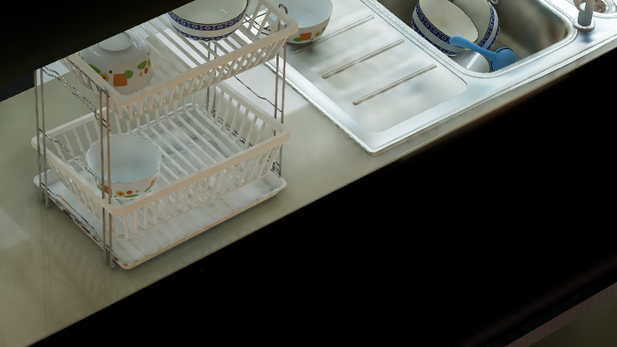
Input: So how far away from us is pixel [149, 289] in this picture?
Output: The depth is 14.0 ft.
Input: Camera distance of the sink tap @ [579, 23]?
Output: Depth: 16.0 ft.
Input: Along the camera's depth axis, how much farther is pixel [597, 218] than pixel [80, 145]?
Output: The gap is 2.8 ft.
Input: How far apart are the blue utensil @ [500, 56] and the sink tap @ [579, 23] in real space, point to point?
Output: Close to 0.7 ft.
